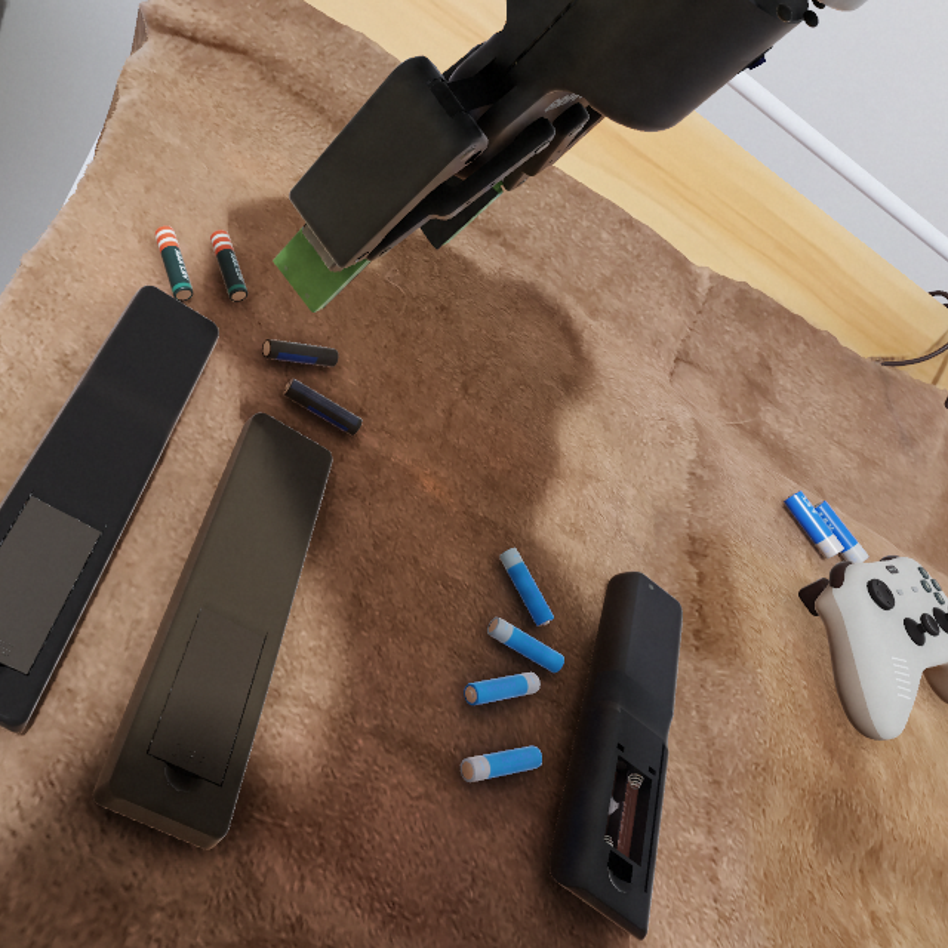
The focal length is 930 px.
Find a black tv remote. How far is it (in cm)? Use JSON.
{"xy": [126, 388], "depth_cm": 40.9}
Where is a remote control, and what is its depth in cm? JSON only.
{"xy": [254, 501], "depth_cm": 41.6}
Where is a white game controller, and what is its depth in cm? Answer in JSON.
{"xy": [888, 653], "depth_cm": 55.2}
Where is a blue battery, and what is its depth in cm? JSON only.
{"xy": [492, 691], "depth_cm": 44.4}
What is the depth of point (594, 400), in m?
0.651
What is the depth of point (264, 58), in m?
0.614
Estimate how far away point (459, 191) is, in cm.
28.3
